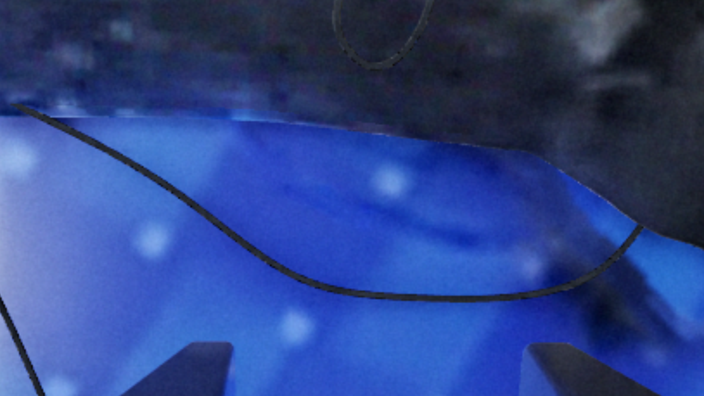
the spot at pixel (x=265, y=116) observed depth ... 14.7 cm
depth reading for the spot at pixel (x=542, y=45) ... 14.2 cm
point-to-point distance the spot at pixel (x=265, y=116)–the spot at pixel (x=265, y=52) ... 0.8 cm
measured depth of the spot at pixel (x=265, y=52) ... 14.5 cm
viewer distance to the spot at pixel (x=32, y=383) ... 14.8 cm
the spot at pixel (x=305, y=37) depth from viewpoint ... 14.4 cm
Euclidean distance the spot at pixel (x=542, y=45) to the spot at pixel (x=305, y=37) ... 3.0 cm
